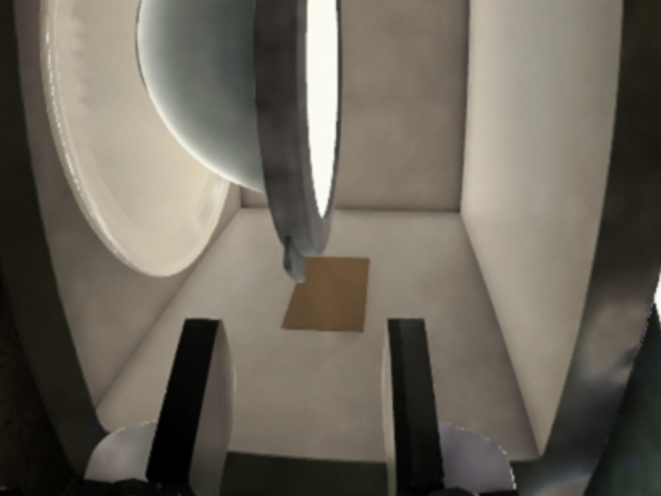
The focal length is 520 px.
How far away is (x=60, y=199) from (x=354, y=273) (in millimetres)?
210

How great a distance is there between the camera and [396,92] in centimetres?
42.9

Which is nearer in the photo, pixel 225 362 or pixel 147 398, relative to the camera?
pixel 225 362

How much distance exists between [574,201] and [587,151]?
2.1 centimetres

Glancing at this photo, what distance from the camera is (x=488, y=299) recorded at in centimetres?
32.3

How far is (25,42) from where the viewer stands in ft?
0.535

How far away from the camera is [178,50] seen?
19.2 cm

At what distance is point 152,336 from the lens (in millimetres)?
290

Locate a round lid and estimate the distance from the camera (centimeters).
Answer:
(298,16), 14.9 centimeters

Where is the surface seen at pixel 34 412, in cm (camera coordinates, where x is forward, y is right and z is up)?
(24.0, -15.8, -9.1)

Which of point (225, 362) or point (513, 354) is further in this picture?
point (513, 354)

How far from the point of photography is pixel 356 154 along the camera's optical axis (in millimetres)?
455

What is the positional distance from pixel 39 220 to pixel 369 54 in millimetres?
322

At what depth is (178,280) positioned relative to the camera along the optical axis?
1.111 feet

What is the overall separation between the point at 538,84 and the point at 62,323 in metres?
0.231

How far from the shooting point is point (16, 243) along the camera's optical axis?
0.178 m

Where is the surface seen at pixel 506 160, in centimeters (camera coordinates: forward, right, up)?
(28.5, 10.1, 5.0)
